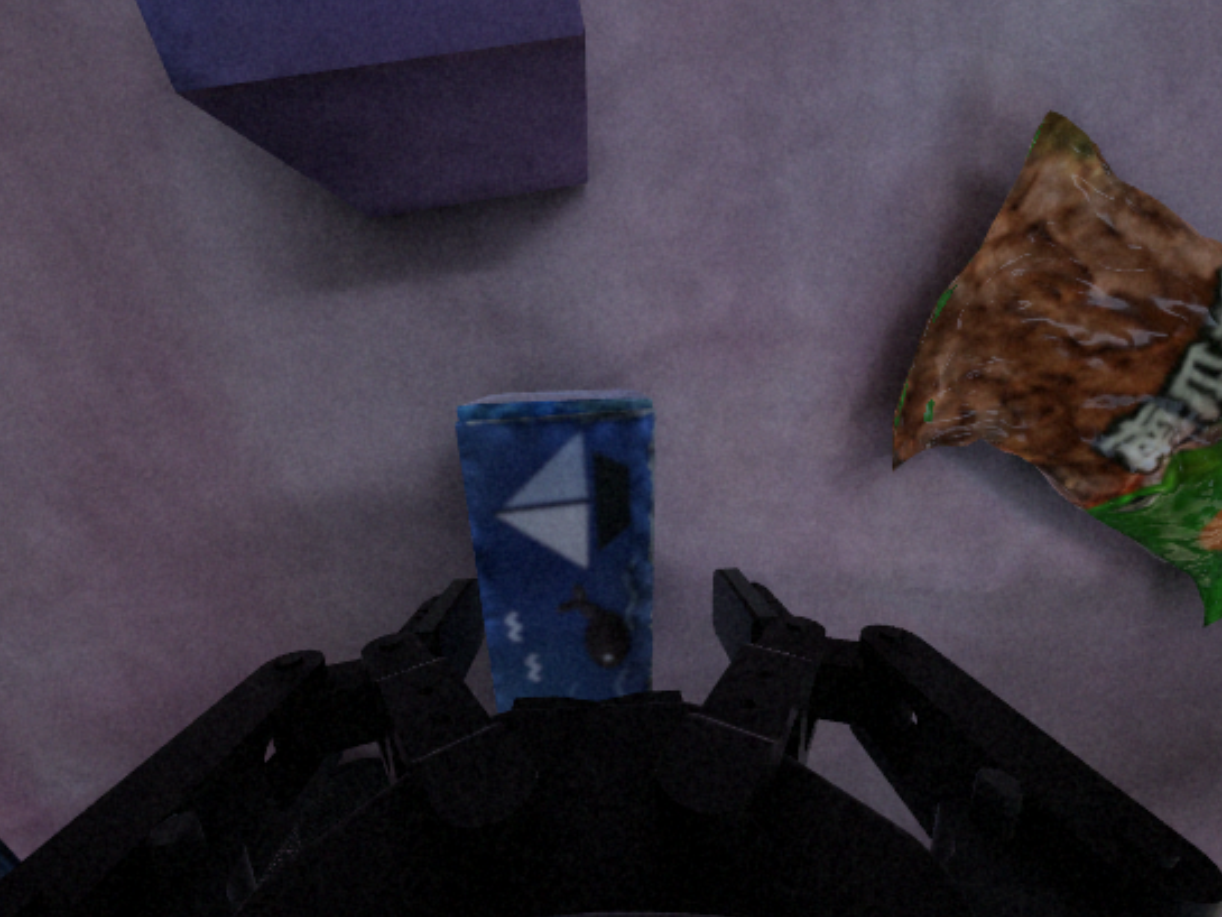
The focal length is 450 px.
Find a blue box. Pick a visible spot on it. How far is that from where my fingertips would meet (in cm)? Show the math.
Where the fingertips would meet: pixel (597, 600), depth ≈ 15.1 cm
Blue box: pixel (525, 516), depth ≈ 11.7 cm
Forward = object depth − fingertip depth = 11.7 − 15.1 = -3.4 cm
Right of the fingertips ≈ -1.7 cm
Down from the fingertips ≈ -2.7 cm
Total distance = √(forward² + right² + down²) = √((-3.4)² + (-1.7)² + (-2.7)²) = 4.7 cm
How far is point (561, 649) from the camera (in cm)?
13.0
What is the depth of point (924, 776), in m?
0.080
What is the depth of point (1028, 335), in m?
0.141
